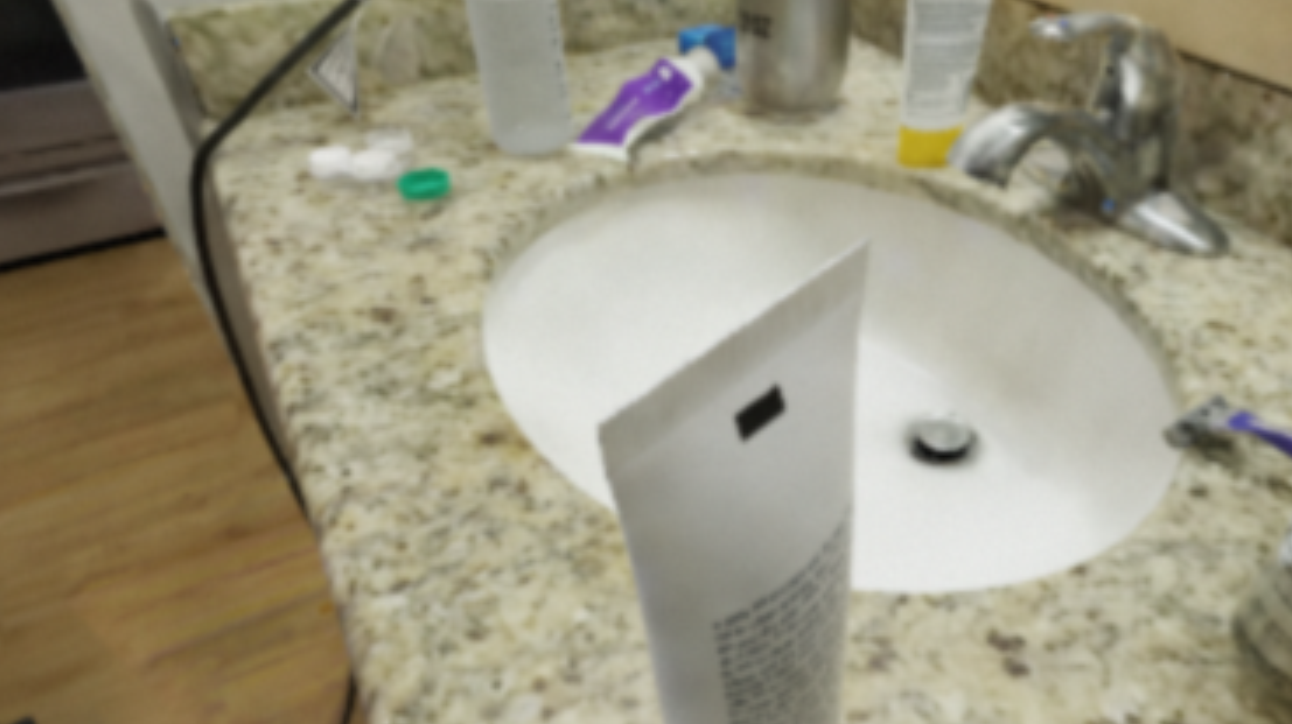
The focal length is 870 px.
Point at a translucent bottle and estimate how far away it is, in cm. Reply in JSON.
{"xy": [530, 120], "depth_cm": 60.0}
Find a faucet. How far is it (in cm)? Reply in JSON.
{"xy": [1136, 173], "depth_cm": 52.1}
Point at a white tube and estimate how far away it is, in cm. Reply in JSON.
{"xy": [723, 648], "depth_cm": 14.0}
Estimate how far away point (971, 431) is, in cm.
63.0
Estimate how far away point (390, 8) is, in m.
0.680
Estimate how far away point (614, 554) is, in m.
0.347
